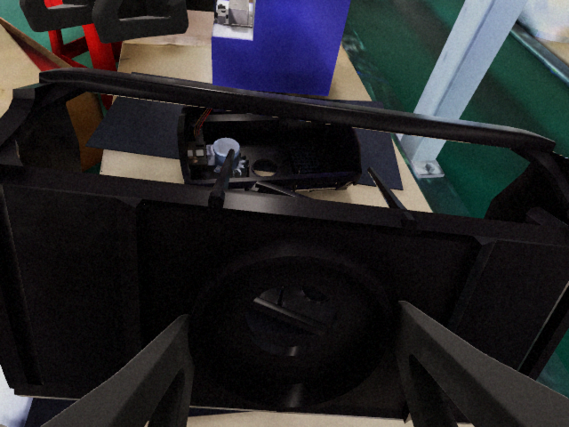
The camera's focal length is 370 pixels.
Which is nearest the camera out of pixel [59, 25] and pixel [153, 284]?
Pixel [153, 284] is the nearer one.
Distance of pixel [165, 366] from the lens?
Looks like 8.8 cm.
Any idea how far pixel [165, 366] is from pixel [59, 25]?
Straight line: 20.4 cm.
Estimate the camera's range to pixel [77, 108].
Looks like 123.1 cm.
Am I right that pixel [92, 70] is closer to the camera than pixel [374, 92], or not? Reply YES or NO.
YES
What's the distance between pixel [153, 284] and pixel [92, 70]?
About 7.3 cm apart.
